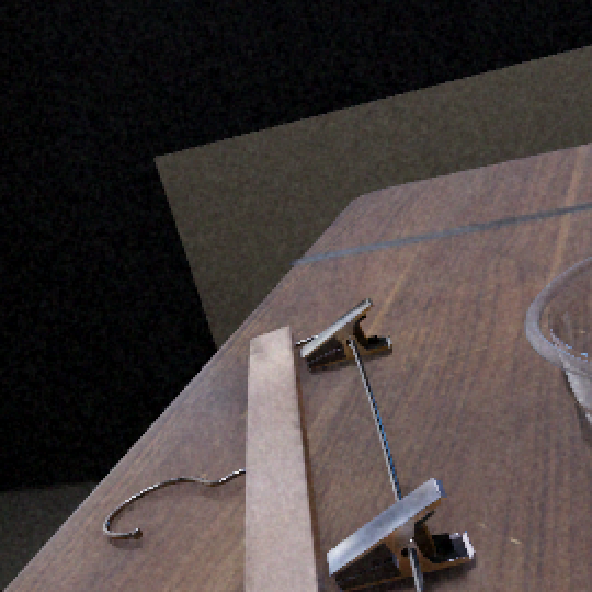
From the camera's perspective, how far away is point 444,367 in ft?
1.728

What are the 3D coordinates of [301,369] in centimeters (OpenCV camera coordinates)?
(0.3, 4.4, 58.4)

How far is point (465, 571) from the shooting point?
34.1 centimetres

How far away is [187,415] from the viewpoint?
0.564 meters

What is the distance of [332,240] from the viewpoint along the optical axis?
867 mm

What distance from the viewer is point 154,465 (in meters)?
0.507

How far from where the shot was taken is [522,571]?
33.1cm

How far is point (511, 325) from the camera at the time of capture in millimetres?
557

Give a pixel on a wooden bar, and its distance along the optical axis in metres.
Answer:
(272,522), 0.386 metres

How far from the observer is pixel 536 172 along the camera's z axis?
89.3 centimetres

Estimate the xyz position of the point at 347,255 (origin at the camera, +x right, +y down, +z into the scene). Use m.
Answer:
(0.041, -0.031, 0.804)

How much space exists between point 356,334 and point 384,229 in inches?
11.66
